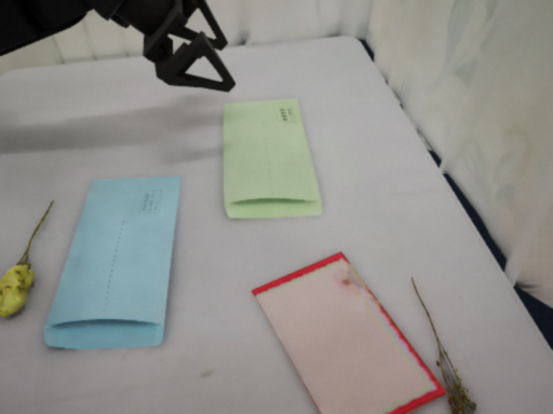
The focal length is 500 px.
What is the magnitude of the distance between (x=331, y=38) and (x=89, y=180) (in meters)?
0.490

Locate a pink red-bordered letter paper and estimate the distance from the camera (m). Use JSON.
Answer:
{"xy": [341, 339], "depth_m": 0.458}

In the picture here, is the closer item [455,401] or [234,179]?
[455,401]

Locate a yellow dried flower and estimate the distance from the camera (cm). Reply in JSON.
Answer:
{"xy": [12, 298], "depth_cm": 47.2}

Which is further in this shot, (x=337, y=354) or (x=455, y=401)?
(x=337, y=354)

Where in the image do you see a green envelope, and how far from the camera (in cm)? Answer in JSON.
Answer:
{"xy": [255, 147], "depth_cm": 63.9}

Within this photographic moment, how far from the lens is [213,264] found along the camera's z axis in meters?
0.525

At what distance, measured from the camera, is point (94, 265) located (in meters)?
0.497

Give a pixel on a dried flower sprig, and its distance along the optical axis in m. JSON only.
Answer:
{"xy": [458, 408], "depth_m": 0.412}

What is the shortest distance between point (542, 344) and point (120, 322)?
0.391 metres

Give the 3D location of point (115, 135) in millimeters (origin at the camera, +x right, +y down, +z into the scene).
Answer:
(-222, -99, 684)

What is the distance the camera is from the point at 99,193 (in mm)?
596

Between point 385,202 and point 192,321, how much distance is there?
26.2 centimetres

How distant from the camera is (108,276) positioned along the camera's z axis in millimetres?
489

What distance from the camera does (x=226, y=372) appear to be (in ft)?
1.447

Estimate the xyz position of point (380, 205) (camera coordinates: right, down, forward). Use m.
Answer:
(0.122, -0.002, 0.583)

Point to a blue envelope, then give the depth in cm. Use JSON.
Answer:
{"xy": [119, 215], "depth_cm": 55.8}

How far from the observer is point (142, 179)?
2.021 ft

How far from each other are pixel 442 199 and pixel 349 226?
12.1 cm

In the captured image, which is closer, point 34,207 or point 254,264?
point 254,264

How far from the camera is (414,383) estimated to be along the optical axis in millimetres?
428

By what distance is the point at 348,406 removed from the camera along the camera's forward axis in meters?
0.415
